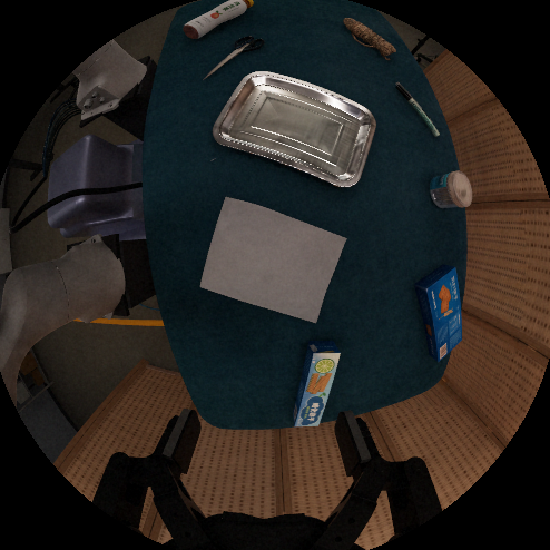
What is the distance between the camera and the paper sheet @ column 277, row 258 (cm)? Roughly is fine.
Around 32 centimeters.

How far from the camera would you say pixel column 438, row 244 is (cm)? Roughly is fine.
Around 32 centimeters.

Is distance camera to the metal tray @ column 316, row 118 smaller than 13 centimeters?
No.

